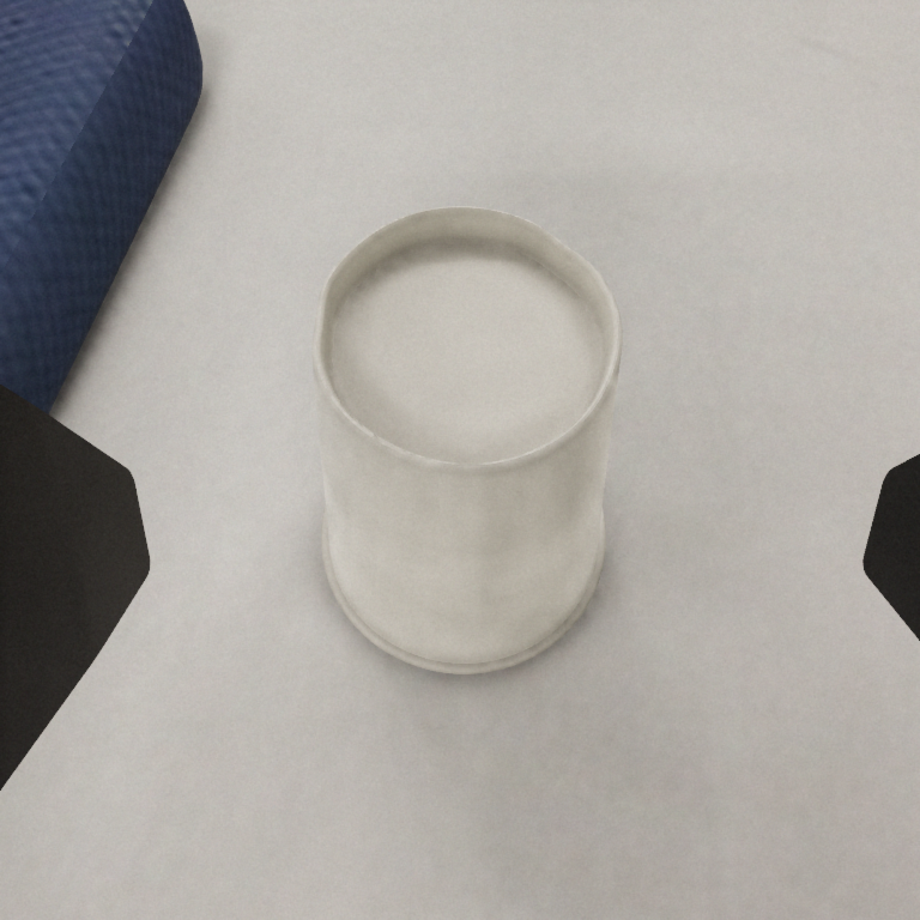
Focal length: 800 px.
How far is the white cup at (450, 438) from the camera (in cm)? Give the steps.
Physical size ≈ 5.2 cm
Edges: (317, 428), (608, 451)
Size in the image = √((608 − 317)² + (451 − 428)²) = 292 px
Depth = focal length × physical size / size in the image = 800 × 5.2 / 292 = 14.2 cm
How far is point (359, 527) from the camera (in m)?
0.156
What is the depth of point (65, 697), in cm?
6.5
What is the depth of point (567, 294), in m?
0.145
